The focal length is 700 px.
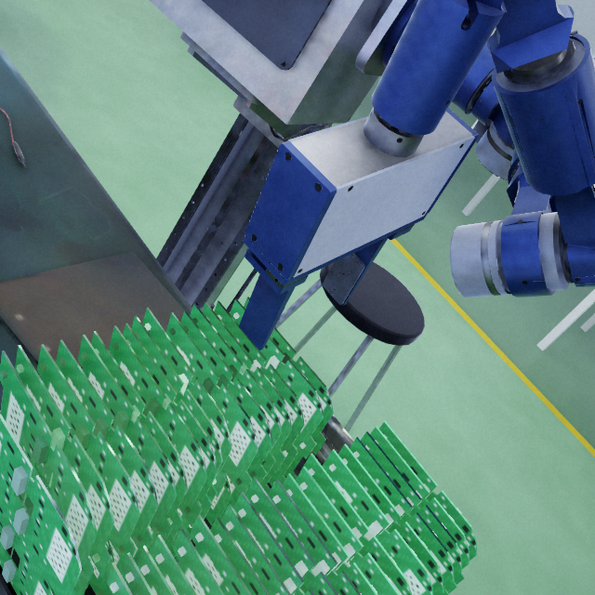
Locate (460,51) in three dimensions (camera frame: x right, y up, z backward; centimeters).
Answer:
(8.7, 13.1, -37.2)

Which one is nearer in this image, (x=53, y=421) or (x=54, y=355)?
(x=53, y=421)

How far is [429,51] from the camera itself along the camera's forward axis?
37.5 centimetres

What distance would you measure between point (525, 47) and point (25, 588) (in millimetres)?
474

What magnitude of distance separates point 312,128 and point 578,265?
0.676 m

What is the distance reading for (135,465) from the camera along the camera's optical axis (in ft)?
1.460

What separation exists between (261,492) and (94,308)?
39.6 cm

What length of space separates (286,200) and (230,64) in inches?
22.62

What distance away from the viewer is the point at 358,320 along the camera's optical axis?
5.682 ft

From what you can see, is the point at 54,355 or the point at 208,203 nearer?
the point at 54,355

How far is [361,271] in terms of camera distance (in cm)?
56.3

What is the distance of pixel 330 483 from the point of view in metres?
0.520

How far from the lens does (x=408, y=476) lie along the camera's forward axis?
0.584 meters

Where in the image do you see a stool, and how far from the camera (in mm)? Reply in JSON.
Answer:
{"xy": [396, 325], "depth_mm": 1781}

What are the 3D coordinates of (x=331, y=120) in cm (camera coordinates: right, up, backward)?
(4.8, 25.2, -99.7)

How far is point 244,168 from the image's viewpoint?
4.120 ft

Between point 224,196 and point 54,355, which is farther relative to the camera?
point 224,196

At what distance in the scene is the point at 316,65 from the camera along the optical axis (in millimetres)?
862
